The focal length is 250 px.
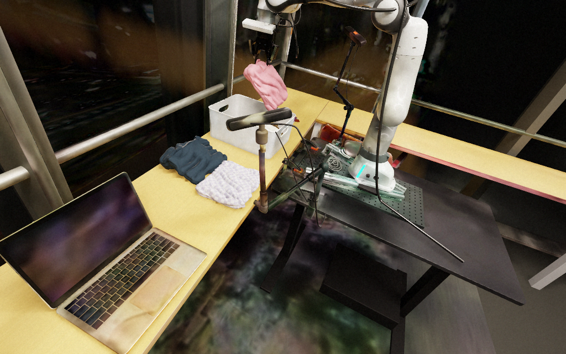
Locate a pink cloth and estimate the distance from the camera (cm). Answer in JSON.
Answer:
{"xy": [276, 97], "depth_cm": 122.9}

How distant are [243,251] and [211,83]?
109.4 cm

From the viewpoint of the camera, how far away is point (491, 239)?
110.6 centimetres

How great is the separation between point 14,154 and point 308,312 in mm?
1438

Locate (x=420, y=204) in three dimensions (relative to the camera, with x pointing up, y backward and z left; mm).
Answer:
(-128, -1186, -645)

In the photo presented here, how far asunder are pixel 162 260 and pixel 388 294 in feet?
4.368

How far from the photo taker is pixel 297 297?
1523 mm

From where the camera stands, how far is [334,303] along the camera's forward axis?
153.1 centimetres

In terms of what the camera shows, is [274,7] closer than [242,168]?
Yes

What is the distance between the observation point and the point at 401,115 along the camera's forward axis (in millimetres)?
910

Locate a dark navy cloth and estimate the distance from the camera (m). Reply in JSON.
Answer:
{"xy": [193, 169], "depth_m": 1.045}

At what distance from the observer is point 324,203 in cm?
107.1

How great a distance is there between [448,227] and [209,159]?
1093 millimetres

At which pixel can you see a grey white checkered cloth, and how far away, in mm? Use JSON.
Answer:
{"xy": [229, 188], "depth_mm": 994}

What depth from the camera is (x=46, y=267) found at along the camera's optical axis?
57.6 cm

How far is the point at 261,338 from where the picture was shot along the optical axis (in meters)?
1.314

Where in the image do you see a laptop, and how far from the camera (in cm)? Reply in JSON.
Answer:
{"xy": [150, 270], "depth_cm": 71.0}

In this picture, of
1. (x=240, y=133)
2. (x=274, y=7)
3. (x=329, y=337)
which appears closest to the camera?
(x=274, y=7)

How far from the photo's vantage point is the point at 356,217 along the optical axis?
41.06 inches

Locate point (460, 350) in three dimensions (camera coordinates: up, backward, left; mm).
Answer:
(-991, -1445, -1013)

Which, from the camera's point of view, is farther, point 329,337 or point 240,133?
point 329,337
